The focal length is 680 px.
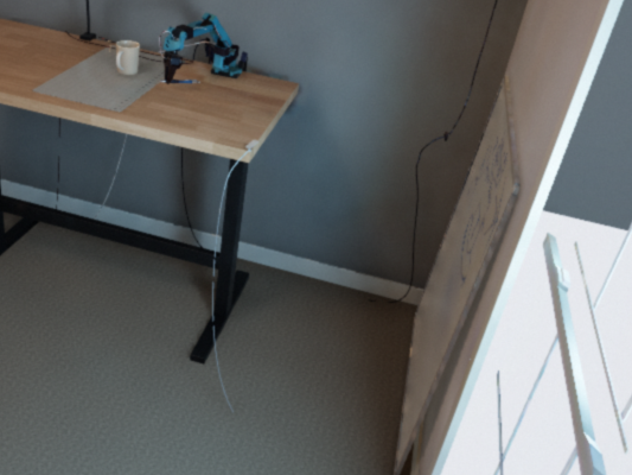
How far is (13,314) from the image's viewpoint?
2517 millimetres

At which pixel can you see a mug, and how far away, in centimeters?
(126,57), 225.0 centimeters

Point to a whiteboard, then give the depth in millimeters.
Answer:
(478,211), 2078 millimeters

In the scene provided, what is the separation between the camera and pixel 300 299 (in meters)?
2.889

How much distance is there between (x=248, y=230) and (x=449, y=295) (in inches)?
43.83

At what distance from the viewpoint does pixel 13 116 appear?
115.82 inches

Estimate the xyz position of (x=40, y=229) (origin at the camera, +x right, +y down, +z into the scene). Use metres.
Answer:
(-1.226, -0.033, 2.988)

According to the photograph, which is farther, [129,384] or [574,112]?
[129,384]

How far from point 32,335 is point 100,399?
0.405m

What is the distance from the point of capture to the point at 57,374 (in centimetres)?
231.3

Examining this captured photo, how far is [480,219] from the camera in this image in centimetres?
200.0

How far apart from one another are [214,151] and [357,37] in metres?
0.813

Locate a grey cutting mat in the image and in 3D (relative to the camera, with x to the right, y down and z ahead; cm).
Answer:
(94, 75), at (-74.8, -54.6, 224.8)

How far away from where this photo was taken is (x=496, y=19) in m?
2.348

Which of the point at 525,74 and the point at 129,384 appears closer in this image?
the point at 525,74

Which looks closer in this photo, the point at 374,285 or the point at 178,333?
the point at 178,333

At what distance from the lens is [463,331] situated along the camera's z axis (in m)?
1.961

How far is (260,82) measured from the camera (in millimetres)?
2429

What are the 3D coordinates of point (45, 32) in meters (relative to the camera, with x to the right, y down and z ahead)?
(-1.034, -0.782, 2.530)

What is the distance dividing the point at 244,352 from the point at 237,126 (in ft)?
2.969
